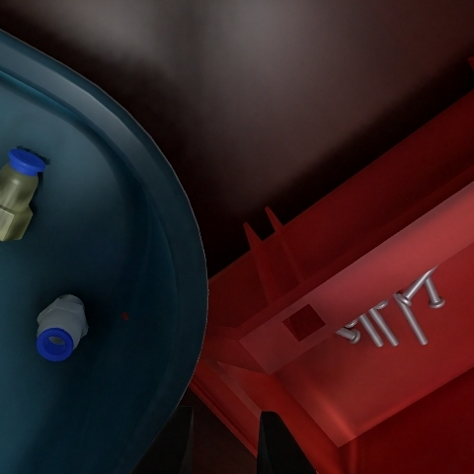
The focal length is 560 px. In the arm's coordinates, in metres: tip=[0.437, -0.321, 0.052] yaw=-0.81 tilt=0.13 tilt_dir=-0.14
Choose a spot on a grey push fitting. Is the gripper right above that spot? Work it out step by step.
Grey push fitting: at (64, 324)
Going straight down, the gripper lands at: (216, 360)
Gap right in the picture ≈ -0.042 m
Gap up in the picture ≈ -0.007 m (measured parallel to the ground, though from here the point appears above the landing spot)
Picture right, in the arm's axes = (cos(yaw), sin(yaw)) = (cos(-0.81), sin(-0.81)) = (0.689, -0.724)
Picture up, in the arm's axes = (-sin(yaw), cos(yaw)) = (0.724, 0.689)
Move = gap right × picture right + gap up × picture up = -0.042 × (0.689, -0.724) + (-0.007) × (0.724, 0.689) = (-0.034, 0.026) m
New position = tip + move = (0.437, -0.321) + (-0.034, 0.026) = (0.403, -0.295) m
Length of the move = √((-0.034)² + 0.026²) = 0.043 m
Lined up (within 0.02 m)? 0.043 ≥ 0.02, so no
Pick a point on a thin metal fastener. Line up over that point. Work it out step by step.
Thin metal fastener: at (380, 321)
Going straight down, the gripper lands at: (216, 360)
Gap right in the picture ≈ 0.056 m
Gap up in the picture ≈ -0.015 m (measured parallel to the ground, though from here the point appears above the landing spot)
Picture right, in the arm's axes = (cos(yaw), sin(yaw)) = (cos(-0.81), sin(-0.81)) = (0.689, -0.724)
Picture up, in the arm's axes = (-sin(yaw), cos(yaw)) = (0.724, 0.689)
Move = gap right × picture right + gap up × picture up = 0.056 × (0.689, -0.724) + (-0.015) × (0.724, 0.689) = (0.028, -0.051) m
New position = tip + move = (0.437, -0.321) + (0.028, -0.051) = (0.465, -0.372) m
Length of the move = √(0.028² + (-0.051)²) = 0.058 m
Lined up already (within 0.02 m)? 0.058 ≥ 0.02, so no
